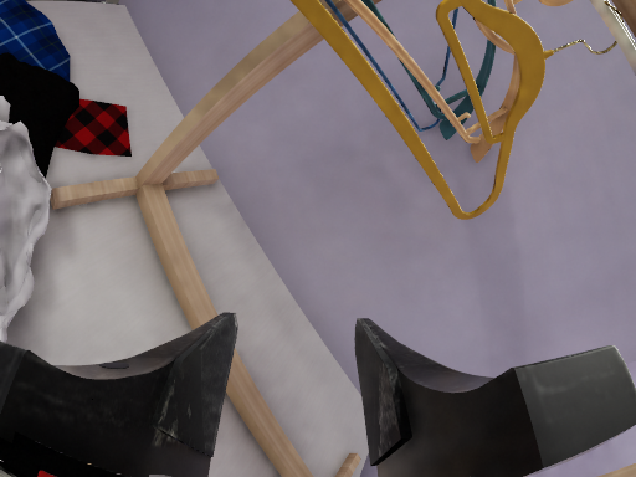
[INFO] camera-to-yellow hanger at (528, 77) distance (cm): 19.0
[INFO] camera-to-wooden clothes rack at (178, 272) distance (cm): 39.3
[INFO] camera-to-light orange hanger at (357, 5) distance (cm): 18.1
